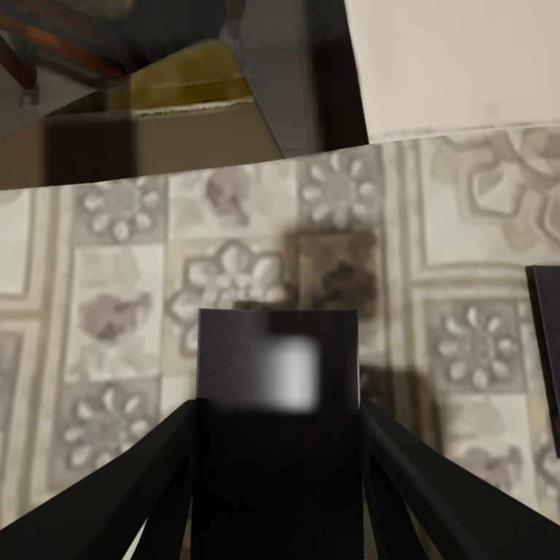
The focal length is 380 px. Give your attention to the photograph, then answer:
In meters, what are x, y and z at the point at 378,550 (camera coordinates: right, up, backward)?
(0.024, -0.066, -0.093)

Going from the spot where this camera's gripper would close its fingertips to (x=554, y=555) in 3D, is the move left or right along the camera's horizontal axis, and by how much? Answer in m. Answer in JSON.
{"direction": "right", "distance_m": 0.036}

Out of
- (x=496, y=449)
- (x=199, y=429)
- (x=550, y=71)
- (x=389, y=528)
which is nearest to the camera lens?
(x=389, y=528)

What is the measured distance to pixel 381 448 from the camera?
90 millimetres

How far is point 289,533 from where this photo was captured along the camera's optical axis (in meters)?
0.112

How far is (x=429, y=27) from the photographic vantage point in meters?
0.197

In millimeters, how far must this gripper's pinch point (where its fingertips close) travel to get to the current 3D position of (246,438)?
12

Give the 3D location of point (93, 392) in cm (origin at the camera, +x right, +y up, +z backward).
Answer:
(-7.5, -4.5, -15.3)

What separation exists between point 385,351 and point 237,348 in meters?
0.074

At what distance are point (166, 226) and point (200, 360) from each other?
7.7 centimetres

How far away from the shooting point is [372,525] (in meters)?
0.097

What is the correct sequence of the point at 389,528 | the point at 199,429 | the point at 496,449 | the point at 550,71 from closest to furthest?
the point at 389,528, the point at 199,429, the point at 496,449, the point at 550,71

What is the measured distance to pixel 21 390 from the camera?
15.1 centimetres

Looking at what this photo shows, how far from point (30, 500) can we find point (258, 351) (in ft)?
0.361

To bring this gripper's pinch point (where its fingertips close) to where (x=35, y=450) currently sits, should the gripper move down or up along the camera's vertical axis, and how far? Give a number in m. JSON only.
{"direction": "down", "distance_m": 0.025}

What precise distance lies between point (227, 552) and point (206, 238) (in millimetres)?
114

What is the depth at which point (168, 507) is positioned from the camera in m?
0.092

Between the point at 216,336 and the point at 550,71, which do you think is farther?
the point at 550,71

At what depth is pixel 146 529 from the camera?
0.089 meters

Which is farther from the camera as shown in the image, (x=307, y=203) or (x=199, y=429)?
(x=307, y=203)

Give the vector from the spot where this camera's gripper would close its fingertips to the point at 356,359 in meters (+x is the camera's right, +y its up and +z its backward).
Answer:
(0.024, 0.017, -0.002)

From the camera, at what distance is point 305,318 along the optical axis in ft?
0.397

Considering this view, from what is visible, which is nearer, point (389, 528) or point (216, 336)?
point (389, 528)

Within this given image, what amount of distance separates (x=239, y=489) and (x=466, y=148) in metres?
0.170

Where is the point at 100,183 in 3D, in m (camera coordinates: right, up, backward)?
(-0.079, 0.042, -0.167)

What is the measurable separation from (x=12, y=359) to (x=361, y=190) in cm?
16.3

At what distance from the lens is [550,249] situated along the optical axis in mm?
172
